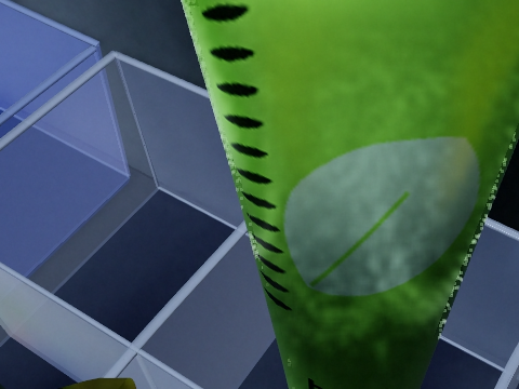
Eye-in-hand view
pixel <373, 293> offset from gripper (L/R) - 3 millimetres to the right
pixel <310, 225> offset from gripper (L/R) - 6 millimetres to the left
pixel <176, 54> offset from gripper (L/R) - 45 millimetres to the left
